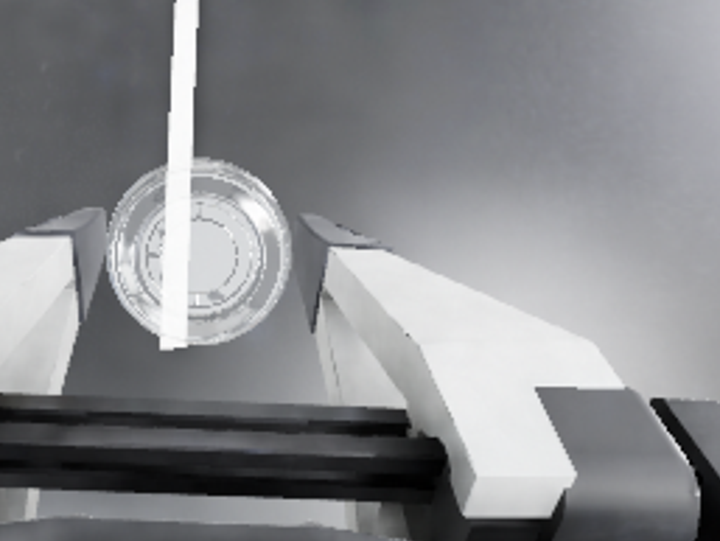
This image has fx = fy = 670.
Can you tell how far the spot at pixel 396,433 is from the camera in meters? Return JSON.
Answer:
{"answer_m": 0.098}
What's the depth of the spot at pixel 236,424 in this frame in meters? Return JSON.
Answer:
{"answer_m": 0.093}
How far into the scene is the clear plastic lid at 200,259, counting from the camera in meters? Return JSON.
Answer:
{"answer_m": 0.162}
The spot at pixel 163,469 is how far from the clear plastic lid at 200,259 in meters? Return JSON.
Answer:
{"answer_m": 0.079}
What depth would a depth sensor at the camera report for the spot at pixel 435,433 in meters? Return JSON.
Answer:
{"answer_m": 0.090}
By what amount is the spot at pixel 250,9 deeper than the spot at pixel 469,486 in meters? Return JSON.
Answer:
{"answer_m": 0.179}
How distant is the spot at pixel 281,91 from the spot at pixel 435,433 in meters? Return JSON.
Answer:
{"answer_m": 0.197}
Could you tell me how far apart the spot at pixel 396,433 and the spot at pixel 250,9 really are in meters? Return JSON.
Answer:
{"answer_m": 0.213}
